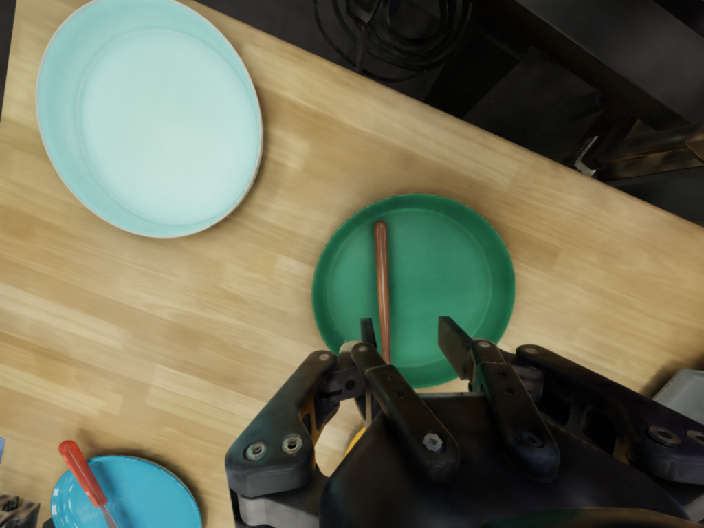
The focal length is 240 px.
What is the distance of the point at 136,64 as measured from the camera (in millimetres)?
208

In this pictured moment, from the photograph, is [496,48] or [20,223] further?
[496,48]

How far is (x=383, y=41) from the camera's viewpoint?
1.021ft

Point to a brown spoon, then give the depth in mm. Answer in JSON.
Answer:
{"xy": [381, 234], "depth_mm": 220}

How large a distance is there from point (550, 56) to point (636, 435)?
243 mm

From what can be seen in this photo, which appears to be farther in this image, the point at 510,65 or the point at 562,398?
the point at 510,65

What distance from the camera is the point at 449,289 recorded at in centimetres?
23.8

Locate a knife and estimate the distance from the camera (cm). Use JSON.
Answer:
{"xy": [91, 489], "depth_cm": 26.6}

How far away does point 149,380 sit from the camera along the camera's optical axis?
0.264m

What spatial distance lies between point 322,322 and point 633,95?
29.9 cm

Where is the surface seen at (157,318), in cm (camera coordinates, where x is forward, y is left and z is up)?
(25.1, 20.2, -5.7)

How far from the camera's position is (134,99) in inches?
8.39

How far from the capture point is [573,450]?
0.066 meters

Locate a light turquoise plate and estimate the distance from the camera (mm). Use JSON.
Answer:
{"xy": [163, 109], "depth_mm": 214}

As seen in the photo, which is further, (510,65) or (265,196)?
(510,65)

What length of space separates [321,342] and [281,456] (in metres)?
0.191

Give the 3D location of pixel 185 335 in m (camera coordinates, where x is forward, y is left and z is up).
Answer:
(0.254, 0.174, -0.075)

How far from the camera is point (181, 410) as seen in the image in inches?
10.62

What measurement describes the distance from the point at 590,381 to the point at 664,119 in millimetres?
226

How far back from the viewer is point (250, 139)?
217 millimetres
